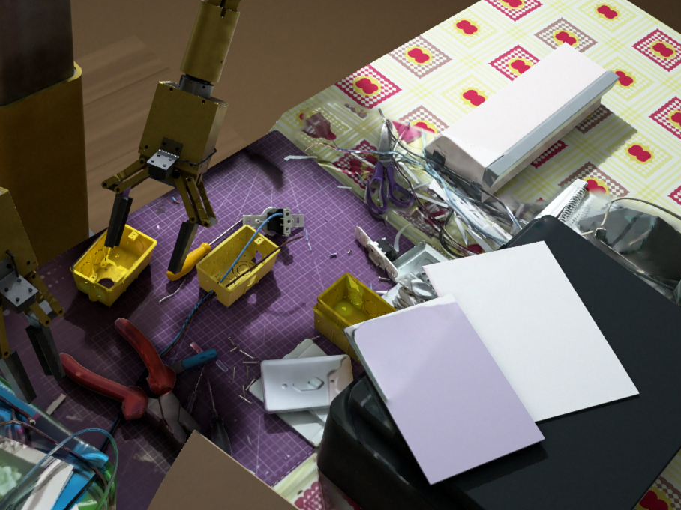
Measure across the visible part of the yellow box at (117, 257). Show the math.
Real size ≈ 10.9 cm
Edges: (85, 292), (141, 232)
Size in the image = √((141 - 85)² + (292 - 232)²) = 82 px
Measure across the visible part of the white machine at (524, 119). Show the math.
Real size ≈ 12.1 cm
Edges: (500, 89), (548, 148)
Size in the image = √((548 - 500)² + (148 - 89)²) = 76 px
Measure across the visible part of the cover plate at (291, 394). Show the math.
Real size ≈ 11.7 cm
Edges: (262, 387), (353, 378)
Size in the image = √((353 - 262)² + (387 - 378)²) = 91 px
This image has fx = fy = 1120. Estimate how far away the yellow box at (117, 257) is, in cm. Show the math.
Depth = focal length · real size / size in the image = 1120 · 10.9 / 82 = 148.9 cm
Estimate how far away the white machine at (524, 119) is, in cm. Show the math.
Depth = focal length · real size / size in the image = 1120 · 12.1 / 76 = 178.3 cm
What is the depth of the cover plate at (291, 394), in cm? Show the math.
Depth = focal length · real size / size in the image = 1120 · 11.7 / 91 = 144.0 cm
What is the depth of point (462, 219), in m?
1.660
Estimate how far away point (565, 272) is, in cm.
143.1
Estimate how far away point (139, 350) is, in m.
1.415
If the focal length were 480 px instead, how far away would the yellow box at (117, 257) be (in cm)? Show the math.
Depth = focal length · real size / size in the image = 480 · 10.9 / 82 = 63.8 cm
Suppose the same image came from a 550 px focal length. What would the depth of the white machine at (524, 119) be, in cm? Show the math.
Depth = focal length · real size / size in the image = 550 · 12.1 / 76 = 87.6 cm
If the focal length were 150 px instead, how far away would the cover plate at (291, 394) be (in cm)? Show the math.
Depth = focal length · real size / size in the image = 150 · 11.7 / 91 = 19.3 cm
